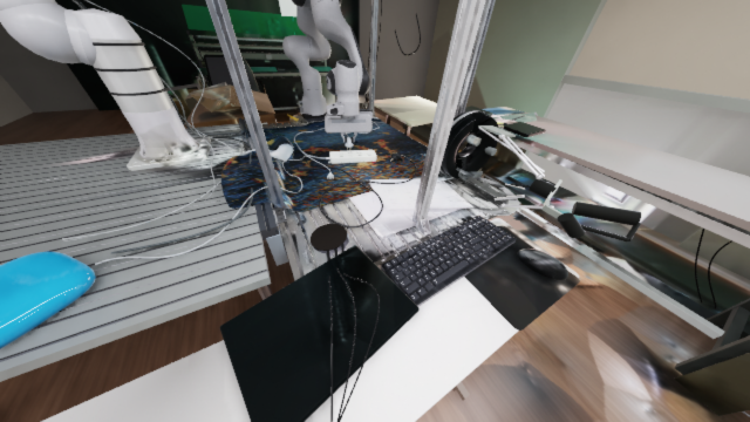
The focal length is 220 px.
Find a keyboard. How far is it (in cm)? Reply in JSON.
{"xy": [459, 253], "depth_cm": 57.9}
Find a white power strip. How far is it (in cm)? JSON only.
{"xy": [352, 155], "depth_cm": 97.1}
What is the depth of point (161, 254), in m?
0.45
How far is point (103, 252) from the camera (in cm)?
44.9
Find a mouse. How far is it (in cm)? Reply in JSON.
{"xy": [549, 264], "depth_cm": 54.6}
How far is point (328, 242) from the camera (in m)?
0.59
